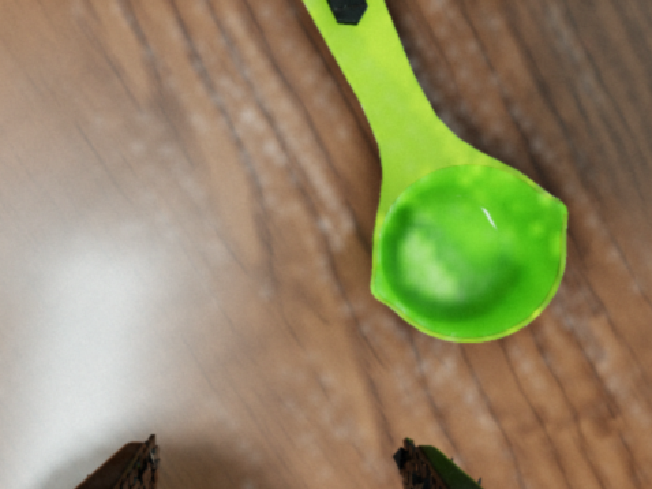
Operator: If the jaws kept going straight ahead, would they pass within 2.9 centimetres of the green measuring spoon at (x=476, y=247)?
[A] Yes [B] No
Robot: B
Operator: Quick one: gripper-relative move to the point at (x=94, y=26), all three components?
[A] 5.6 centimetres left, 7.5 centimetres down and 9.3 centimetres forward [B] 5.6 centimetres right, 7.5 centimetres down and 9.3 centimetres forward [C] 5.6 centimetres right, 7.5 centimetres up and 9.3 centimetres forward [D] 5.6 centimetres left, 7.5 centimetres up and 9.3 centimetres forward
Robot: D
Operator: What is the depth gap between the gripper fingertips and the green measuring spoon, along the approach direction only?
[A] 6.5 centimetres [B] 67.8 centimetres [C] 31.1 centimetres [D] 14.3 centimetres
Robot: A
